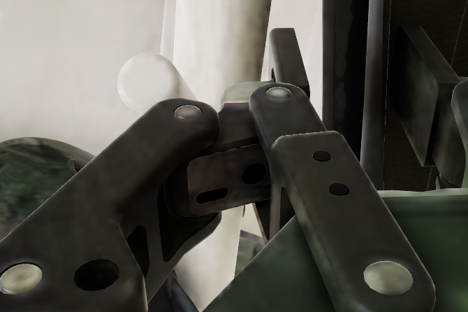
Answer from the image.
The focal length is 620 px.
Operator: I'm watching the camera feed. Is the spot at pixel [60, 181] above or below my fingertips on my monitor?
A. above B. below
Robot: B. below
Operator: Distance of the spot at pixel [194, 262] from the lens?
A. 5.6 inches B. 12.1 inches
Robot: B. 12.1 inches
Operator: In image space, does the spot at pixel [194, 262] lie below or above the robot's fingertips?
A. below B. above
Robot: A. below
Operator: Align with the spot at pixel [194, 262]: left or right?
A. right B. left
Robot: B. left
